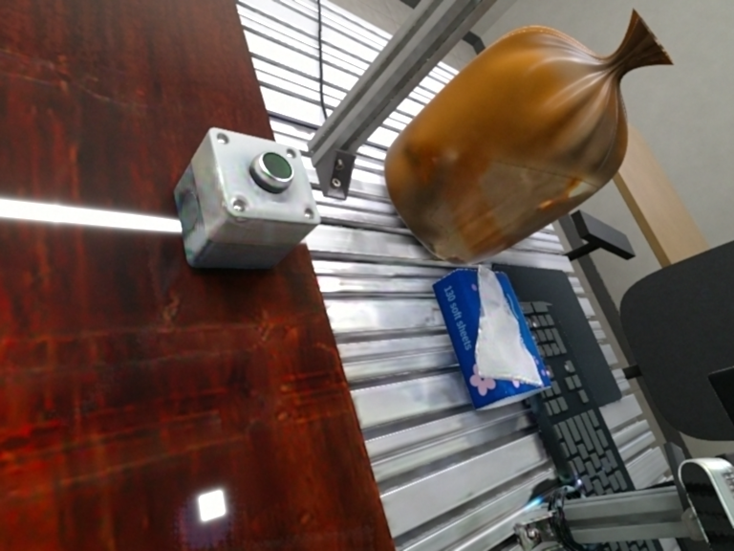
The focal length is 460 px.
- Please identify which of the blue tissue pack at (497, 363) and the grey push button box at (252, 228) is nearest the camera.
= grey push button box
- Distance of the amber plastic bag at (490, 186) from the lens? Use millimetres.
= 440
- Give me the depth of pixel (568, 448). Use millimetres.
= 494
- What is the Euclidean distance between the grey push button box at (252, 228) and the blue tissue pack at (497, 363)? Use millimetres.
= 236
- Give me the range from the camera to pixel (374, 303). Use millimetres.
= 435
